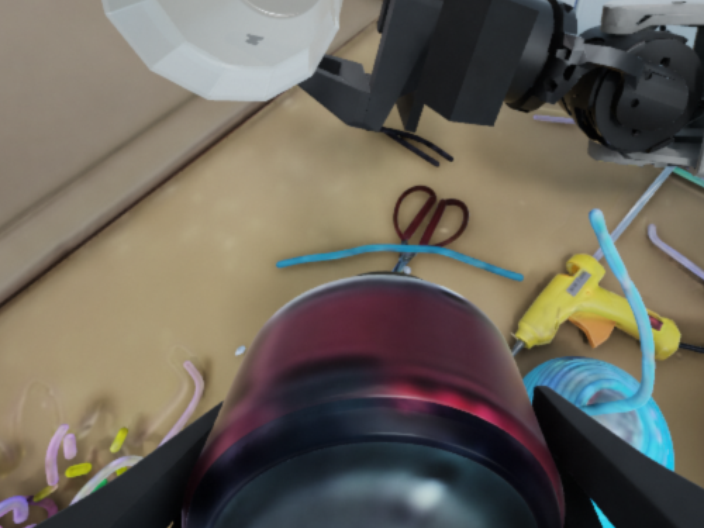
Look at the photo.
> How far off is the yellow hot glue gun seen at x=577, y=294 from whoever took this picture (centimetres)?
36.5 centimetres
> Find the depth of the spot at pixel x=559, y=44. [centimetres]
19.8 centimetres
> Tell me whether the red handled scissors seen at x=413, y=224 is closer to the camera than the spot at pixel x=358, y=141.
Yes
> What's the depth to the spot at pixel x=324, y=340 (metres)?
0.085 metres
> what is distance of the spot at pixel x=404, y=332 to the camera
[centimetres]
8.4 centimetres
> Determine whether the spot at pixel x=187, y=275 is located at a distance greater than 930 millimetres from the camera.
No
